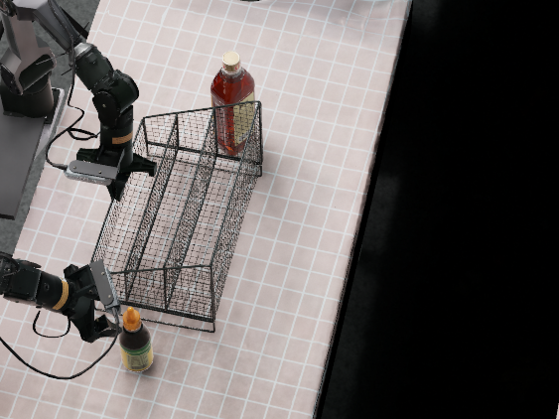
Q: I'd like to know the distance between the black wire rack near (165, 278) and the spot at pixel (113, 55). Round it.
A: 64 cm
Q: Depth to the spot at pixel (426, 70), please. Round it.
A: 477 cm
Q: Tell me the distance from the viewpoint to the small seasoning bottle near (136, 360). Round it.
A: 343 cm
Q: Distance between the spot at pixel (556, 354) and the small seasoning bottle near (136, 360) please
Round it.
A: 125 cm
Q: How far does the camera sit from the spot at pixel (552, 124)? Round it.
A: 467 cm
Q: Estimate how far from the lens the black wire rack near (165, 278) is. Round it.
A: 339 cm
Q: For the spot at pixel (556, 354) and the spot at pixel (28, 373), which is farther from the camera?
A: The spot at pixel (556, 354)
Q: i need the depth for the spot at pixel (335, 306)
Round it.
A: 354 cm
